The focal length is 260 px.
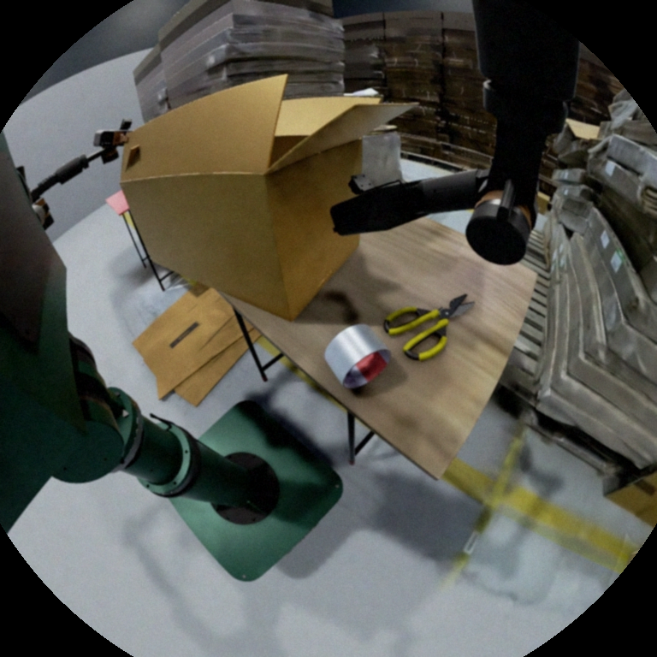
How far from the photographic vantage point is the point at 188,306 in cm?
160.5

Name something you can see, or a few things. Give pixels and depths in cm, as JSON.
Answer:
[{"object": "brown cardboard box", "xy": [212, 175], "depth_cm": 30.0}]

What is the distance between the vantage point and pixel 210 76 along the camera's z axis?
857mm

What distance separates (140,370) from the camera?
1.303 m

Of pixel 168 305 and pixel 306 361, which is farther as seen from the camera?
pixel 168 305

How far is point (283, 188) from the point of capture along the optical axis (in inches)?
11.93

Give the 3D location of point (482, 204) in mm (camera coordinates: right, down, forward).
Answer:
(116, -94, 159)

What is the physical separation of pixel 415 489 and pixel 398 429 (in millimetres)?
798

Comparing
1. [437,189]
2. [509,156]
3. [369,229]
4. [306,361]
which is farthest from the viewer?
[306,361]

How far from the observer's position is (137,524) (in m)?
0.746

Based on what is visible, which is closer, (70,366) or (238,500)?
(70,366)

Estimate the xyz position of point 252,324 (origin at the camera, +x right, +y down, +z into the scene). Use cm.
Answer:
(-13.9, -0.7, 47.1)

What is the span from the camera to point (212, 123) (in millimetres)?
275

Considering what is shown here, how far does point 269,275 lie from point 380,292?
22.2 centimetres

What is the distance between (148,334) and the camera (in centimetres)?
146.8

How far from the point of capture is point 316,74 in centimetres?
117.7

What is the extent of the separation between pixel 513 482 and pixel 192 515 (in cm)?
129.0

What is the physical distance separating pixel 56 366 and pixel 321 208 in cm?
40.7
